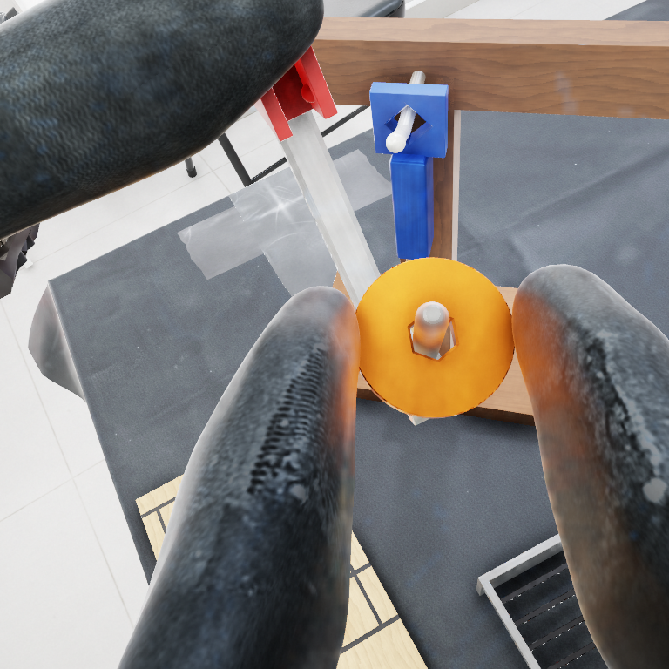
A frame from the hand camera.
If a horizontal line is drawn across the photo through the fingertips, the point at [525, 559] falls below it.
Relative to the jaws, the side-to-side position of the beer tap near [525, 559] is 7.5 centimetres right.
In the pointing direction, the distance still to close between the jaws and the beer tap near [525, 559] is 11.4 centimetres.
